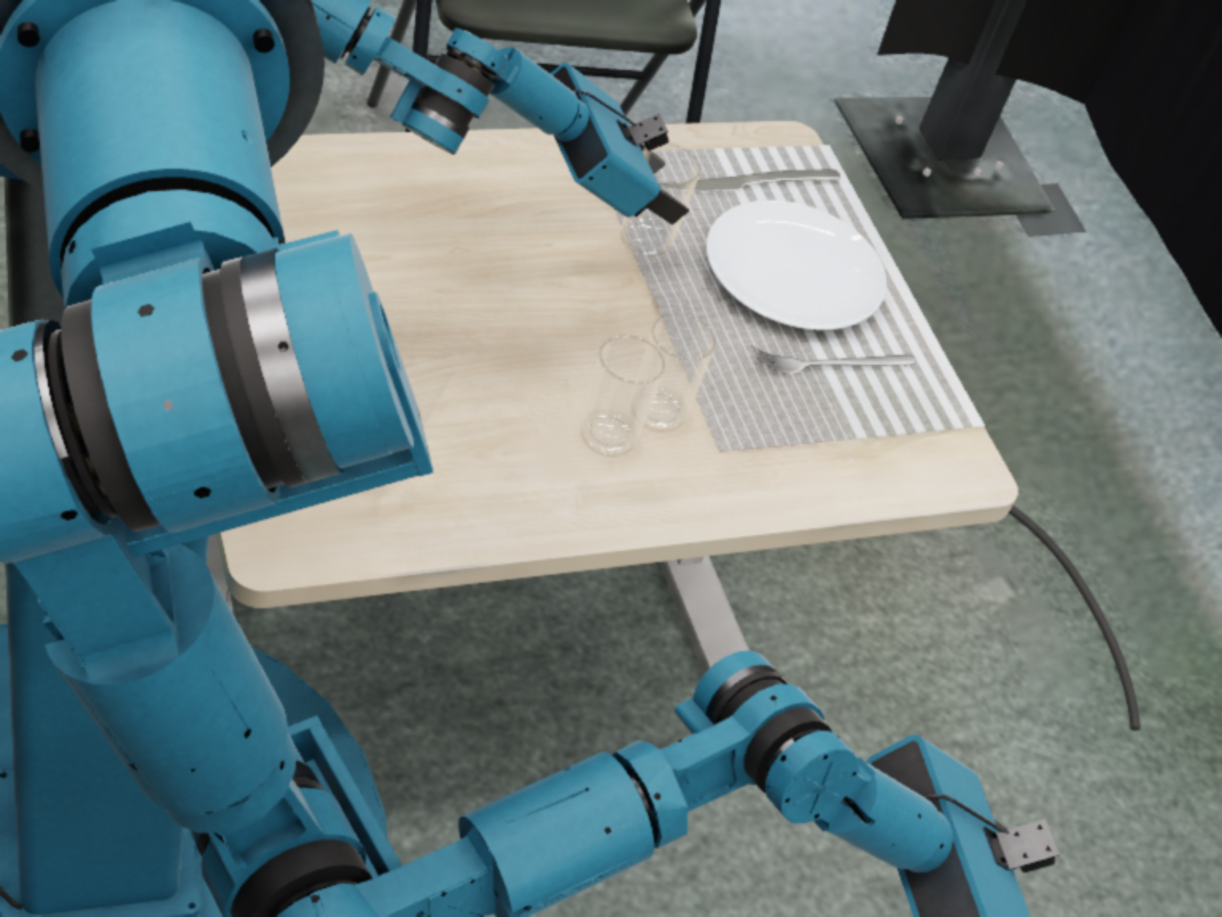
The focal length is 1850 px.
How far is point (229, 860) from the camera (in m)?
1.00
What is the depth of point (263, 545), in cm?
163.1
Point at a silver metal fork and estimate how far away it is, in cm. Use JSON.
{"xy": [790, 366], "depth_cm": 192.4}
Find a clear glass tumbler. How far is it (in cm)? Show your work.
Pixel: (638, 376)
Endpoints: (600, 454), (639, 337)
Span in the image = sqrt((639 - 600)^2 + (454 - 337)^2) = 123 px
True span ≈ 12.1 cm
Distance from the camera = focal length * true span / span in the image = 1850 * 12.1 / 123 = 182.0 cm
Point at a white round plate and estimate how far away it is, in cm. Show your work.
Pixel: (797, 241)
Endpoints: (712, 223), (879, 306)
Span in the image = sqrt((879 - 712)^2 + (306 - 223)^2) = 186 px
True span ≈ 20.4 cm
Distance from the camera = focal length * true span / span in the image = 1850 * 20.4 / 186 = 202.9 cm
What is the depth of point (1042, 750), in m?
2.44
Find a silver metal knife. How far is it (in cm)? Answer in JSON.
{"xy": [708, 185], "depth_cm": 209.6}
